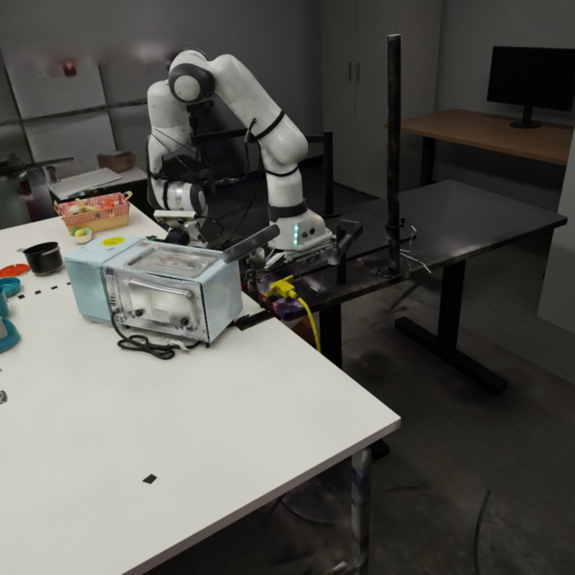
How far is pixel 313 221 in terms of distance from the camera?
5.684ft

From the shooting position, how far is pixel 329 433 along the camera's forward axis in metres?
1.083

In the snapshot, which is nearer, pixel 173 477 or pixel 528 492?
pixel 173 477

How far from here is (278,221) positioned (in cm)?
169.5

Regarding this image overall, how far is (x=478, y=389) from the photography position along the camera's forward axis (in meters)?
2.324

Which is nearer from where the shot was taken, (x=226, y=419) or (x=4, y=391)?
(x=226, y=419)

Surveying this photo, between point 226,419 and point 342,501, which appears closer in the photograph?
point 226,419

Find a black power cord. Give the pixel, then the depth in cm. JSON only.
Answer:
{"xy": [166, 347], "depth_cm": 135.3}

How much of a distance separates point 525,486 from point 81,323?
1594mm

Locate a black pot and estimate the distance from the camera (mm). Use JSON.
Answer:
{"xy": [35, 257], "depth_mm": 1769}

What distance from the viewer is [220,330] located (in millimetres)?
1381

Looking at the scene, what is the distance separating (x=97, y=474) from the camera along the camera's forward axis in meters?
1.022

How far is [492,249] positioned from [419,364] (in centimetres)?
86.5

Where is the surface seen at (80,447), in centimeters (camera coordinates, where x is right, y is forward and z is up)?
(-42.9, 108.8, -33.1)

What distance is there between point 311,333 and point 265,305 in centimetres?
114.9

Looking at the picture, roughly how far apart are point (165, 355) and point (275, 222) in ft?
1.914

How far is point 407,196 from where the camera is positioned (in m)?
2.239

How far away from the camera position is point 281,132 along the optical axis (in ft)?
4.949

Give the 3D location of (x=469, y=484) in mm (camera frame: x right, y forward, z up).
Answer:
(648, 1880, -705)

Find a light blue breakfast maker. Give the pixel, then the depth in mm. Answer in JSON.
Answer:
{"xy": [185, 302], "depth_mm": 1299}
